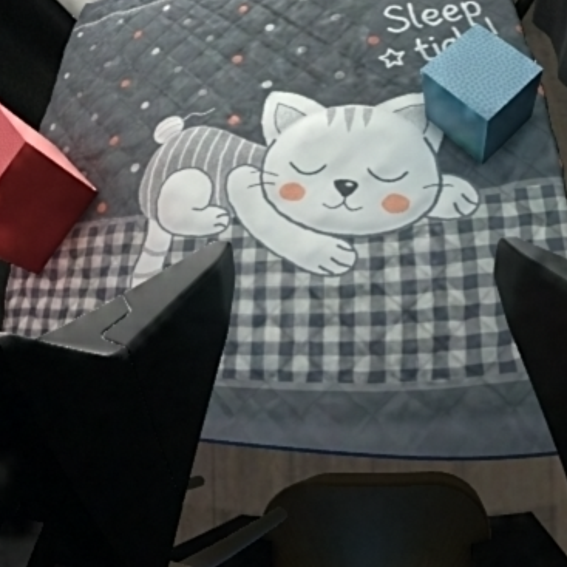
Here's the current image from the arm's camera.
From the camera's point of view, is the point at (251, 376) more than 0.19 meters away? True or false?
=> true
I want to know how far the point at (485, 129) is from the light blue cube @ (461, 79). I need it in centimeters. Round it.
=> 4 centimeters
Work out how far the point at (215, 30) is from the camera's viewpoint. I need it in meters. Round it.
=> 0.44 meters
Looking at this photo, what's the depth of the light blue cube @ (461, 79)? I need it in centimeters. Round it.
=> 28 centimeters
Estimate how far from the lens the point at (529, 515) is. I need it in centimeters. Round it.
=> 84 centimeters
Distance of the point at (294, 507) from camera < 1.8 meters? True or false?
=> true
